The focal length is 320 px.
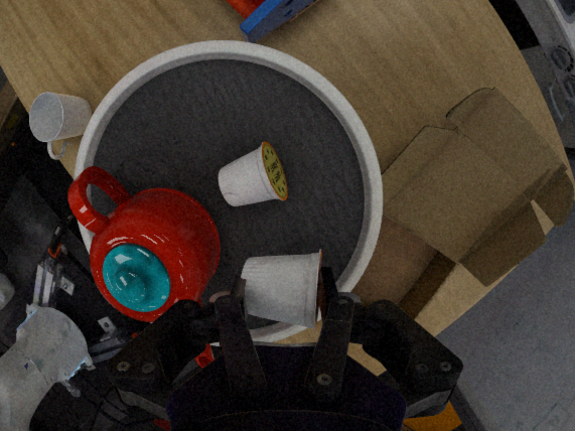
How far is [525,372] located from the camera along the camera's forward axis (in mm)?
701

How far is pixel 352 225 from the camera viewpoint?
292mm

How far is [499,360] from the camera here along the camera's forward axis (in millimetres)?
813

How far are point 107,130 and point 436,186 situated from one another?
37.9cm

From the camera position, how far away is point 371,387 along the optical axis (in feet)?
0.319

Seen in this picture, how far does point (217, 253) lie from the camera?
279mm

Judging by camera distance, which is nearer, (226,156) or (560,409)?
(226,156)

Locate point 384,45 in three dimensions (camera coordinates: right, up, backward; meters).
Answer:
(0.145, 0.248, -0.405)

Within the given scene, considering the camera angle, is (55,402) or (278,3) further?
(55,402)

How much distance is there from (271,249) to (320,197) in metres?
0.068

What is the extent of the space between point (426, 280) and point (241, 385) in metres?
0.467

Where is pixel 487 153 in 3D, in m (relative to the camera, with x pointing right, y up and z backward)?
(0.243, 0.071, -0.325)

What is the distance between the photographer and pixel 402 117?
0.436 metres

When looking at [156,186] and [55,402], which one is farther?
[55,402]

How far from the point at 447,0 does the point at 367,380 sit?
54.2 cm

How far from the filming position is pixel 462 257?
1.395ft

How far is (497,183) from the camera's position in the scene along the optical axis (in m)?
0.344

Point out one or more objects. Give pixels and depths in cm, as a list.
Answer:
- red toy teapot [137,216]: 21.2 cm
- white mug [50,126]: 38.6 cm
